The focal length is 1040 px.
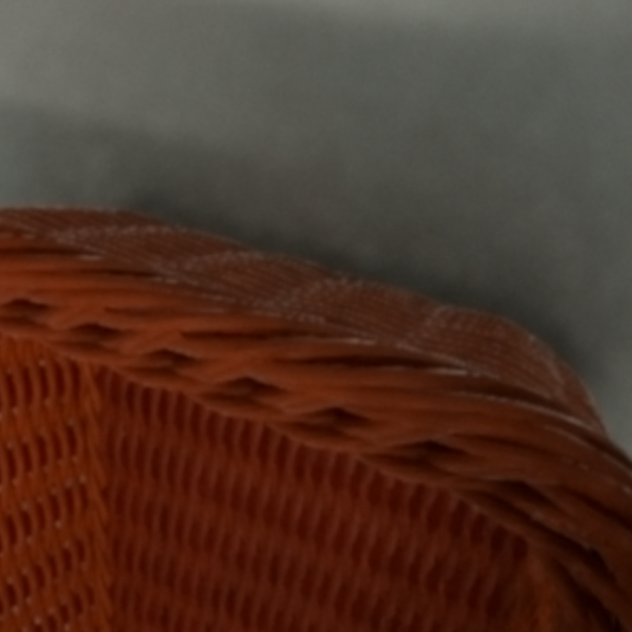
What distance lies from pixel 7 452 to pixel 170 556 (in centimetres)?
6.8

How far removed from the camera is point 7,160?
0.291 metres

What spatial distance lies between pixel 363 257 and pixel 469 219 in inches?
1.15

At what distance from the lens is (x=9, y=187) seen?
29.6 centimetres

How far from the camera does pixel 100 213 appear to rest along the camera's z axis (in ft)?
0.833

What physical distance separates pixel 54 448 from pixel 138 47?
0.126 metres

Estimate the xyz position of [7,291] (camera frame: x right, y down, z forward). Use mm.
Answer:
(-55, -4, 182)

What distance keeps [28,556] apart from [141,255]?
0.149 m

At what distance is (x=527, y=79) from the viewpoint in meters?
0.219

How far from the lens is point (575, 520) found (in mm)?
151

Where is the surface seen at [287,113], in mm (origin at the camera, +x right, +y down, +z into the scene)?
(-7, -47, 246)

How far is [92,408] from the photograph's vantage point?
31.6 cm

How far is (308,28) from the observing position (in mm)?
234

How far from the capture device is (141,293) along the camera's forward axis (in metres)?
0.171

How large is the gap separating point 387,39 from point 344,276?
0.056 metres

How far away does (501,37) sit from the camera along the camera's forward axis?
0.713ft

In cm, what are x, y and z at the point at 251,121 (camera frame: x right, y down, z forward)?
(-1.6, -4.6, 25.1)
